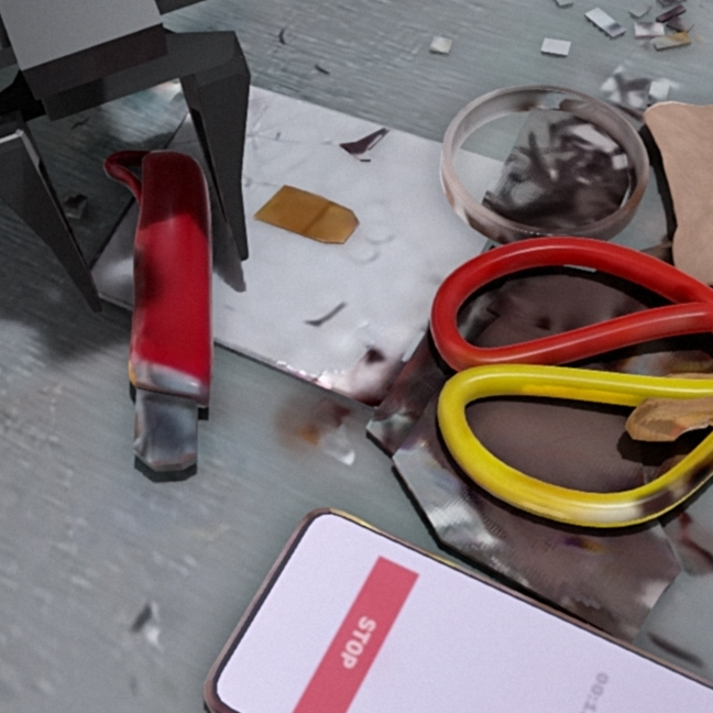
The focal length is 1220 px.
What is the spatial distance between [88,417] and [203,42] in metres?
0.145

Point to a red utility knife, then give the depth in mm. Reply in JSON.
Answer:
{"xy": [183, 360], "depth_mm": 443}

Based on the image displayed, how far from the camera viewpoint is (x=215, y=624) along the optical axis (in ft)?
1.332

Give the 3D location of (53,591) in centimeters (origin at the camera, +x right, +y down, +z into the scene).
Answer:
(-10.4, 8.0, 41.4)

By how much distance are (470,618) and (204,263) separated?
0.171 metres

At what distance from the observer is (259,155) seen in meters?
0.524

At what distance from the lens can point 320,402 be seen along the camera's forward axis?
0.456 metres

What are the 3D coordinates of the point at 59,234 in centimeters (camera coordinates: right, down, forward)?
(-10.6, -4.3, 42.9)

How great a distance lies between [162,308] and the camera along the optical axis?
1.493ft

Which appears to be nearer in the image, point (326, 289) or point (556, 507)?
point (556, 507)

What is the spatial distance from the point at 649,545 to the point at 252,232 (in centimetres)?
20.0

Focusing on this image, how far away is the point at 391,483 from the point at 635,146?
18.4 centimetres

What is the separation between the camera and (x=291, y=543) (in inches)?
16.14

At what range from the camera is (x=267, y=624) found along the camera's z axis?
393mm

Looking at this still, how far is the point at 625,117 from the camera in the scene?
0.537 meters

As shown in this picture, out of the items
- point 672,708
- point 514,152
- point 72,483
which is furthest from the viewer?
point 514,152

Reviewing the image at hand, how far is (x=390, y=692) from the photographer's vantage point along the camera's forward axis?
0.380 metres

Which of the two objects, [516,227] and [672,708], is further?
[516,227]
